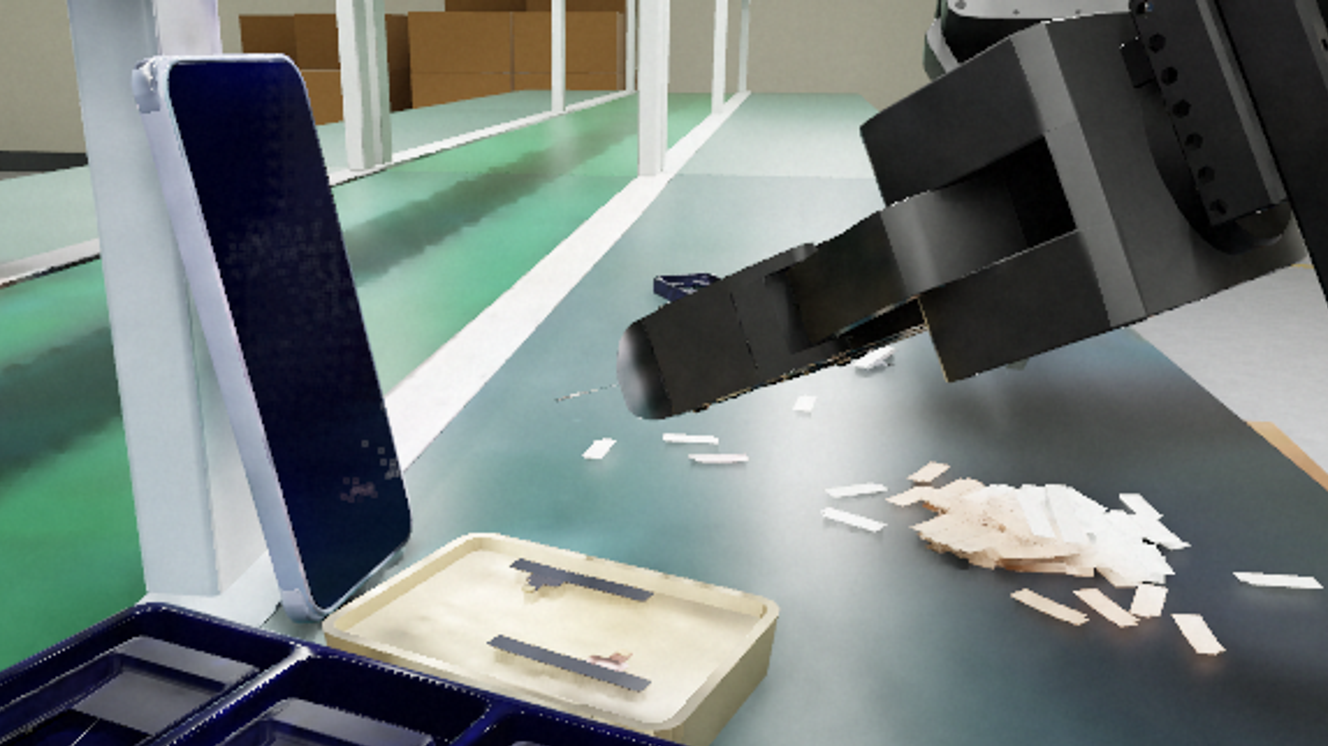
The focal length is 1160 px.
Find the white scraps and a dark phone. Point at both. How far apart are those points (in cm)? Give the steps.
White scraps: pixel (1125, 575), depth: about 35.7 cm
Dark phone: pixel (283, 274), depth: about 32.3 cm
Gap across the image: about 26.5 cm
Depth gap = 35.7 - 32.3 = 3.4 cm
Straight-line distance = sqrt(gap across the image^2 + depth gap^2) = sqrt(26.5^2 + 3.4^2) = 26.7 cm
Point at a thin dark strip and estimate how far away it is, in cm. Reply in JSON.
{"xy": [555, 575], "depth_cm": 31.9}
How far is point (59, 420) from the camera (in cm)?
51.8
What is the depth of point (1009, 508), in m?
0.397
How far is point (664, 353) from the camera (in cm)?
29.2
